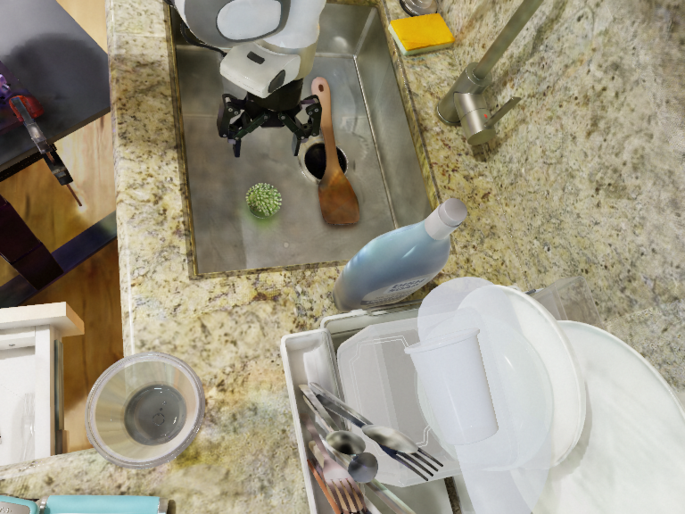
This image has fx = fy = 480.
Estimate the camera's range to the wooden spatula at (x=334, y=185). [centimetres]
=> 93.6
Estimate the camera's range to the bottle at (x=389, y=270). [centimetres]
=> 52.6
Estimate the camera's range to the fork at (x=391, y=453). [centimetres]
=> 43.6
